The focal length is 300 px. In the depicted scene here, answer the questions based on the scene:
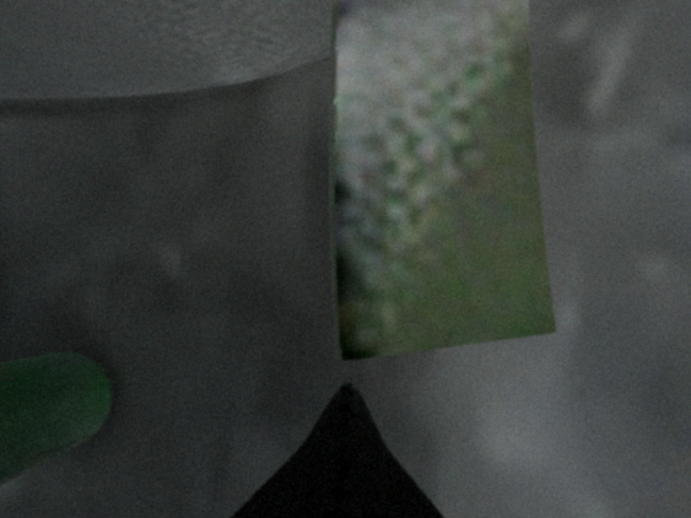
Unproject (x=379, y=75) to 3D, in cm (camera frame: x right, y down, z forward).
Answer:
(1.2, -5.4, 9.4)

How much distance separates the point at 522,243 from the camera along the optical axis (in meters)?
0.08

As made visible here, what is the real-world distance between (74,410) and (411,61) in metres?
0.22

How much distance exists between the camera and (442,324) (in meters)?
0.08

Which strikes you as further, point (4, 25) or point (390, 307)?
point (4, 25)

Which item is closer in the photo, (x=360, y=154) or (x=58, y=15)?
(x=360, y=154)

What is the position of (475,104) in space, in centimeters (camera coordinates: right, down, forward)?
(4.0, -4.5, 9.1)

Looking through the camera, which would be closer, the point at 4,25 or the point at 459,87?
the point at 459,87

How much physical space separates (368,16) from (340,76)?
0.02 m

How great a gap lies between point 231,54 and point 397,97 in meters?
0.13

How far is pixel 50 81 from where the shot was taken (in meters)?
0.20

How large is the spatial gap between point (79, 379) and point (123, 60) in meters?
0.17

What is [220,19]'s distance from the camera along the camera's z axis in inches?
5.85

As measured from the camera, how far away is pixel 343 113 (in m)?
0.09

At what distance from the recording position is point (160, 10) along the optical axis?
5.50 inches

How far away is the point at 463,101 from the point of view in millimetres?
92

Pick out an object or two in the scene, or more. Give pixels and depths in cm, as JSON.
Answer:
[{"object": "pale green rectangular block", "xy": [398, 102], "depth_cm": 9.3}]

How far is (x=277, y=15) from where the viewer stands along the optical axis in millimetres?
153
